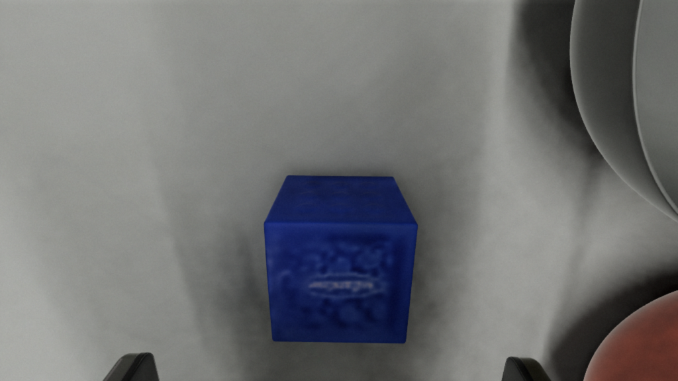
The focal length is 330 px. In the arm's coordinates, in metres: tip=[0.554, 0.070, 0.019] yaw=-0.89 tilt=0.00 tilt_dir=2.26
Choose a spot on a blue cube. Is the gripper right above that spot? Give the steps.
Blue cube: pixel (314, 284)
Where the gripper would land: (332, 278)
Gap right in the picture ≈ -0.006 m
Gap up in the picture ≈ -0.003 m
Picture right, in the arm's axes = (cos(yaw), sin(yaw)) = (cos(-0.89), sin(-0.89)) = (0.629, -0.777)
Picture up, in the arm's axes = (-sin(yaw), cos(yaw)) = (0.777, 0.629)
Move = gap right × picture right + gap up × picture up = -0.006 × (0.629, -0.777) + (-0.003) × (0.777, 0.629) = (-0.006, 0.003) m
Goal = tip + move = (0.554, 0.070) + (-0.006, 0.003) = (0.548, 0.073) m
Length of the move = √((-0.006)² + 0.003²) = 0.007 m
Lined up (within 0.02 m)? 0.007 < 0.02, so yes
